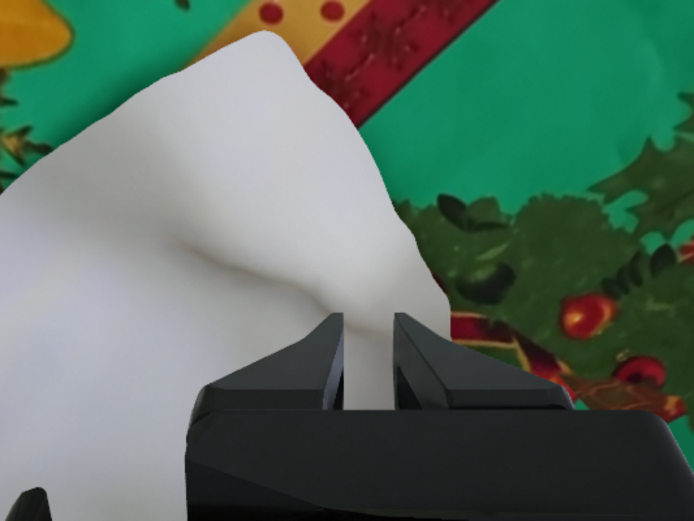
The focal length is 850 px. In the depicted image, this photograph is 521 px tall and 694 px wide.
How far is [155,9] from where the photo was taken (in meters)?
0.23

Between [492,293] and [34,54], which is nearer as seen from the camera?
[34,54]

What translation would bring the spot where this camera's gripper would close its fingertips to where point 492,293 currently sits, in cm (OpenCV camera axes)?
(4.1, -0.8, 6.6)

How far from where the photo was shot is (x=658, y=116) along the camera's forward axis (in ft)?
0.80

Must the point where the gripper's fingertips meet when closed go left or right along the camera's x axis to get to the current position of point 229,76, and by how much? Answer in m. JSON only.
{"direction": "left", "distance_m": 0.037}

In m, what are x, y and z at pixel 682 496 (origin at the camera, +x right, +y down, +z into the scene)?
(0.043, 0.030, 0.108)

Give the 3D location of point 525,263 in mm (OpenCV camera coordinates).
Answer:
(56, 1, 267)

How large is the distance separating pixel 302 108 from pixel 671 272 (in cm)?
12.7

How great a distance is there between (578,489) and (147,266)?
0.584ft

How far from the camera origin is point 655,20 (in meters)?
0.23

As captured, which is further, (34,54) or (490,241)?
(490,241)

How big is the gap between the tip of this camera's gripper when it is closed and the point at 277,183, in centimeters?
6.0

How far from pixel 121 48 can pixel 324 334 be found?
0.362ft

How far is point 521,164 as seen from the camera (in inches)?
9.89

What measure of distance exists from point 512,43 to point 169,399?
155mm

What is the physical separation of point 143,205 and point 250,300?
0.149 ft

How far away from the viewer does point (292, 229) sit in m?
0.25

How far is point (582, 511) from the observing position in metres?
0.11

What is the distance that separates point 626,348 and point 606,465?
0.581ft

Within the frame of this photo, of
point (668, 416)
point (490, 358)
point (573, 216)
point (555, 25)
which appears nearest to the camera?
point (490, 358)

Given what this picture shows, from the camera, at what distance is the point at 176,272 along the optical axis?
26.3 cm

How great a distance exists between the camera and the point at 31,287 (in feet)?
0.86

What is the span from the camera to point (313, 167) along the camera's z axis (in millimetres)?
244

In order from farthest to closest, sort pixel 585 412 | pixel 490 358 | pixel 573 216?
pixel 573 216, pixel 490 358, pixel 585 412

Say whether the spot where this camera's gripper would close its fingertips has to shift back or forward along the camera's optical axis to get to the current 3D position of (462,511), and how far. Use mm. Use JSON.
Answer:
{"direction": "back", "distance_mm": 96}

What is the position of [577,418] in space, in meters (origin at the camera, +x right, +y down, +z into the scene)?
(0.033, 0.023, 0.123)
